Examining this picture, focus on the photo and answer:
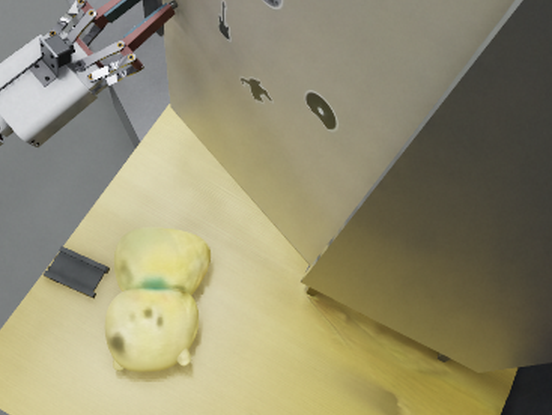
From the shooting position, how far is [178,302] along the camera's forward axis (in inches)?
40.23

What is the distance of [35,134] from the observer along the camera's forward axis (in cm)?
67.4

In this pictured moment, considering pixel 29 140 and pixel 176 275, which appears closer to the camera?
pixel 29 140

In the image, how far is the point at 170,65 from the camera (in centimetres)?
90.8

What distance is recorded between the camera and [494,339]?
0.81 m

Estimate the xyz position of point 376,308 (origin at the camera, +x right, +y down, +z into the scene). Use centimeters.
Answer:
(15.1, 14.8, 94.5)

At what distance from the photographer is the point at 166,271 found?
103.2cm

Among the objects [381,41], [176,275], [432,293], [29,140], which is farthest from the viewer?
[176,275]

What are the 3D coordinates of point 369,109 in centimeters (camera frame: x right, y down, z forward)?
(8.1, -8.5, 53.4)

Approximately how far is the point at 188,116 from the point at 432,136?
0.62 m

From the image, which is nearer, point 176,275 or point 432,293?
point 432,293

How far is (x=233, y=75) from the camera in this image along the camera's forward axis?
0.74 meters

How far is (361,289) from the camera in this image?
0.89m

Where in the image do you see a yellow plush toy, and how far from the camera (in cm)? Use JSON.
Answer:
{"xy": [148, 286], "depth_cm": 102.9}

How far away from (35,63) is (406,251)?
43.4cm

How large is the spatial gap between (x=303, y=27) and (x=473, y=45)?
0.20 metres

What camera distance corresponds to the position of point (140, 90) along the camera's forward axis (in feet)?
5.19

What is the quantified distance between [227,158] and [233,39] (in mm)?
331
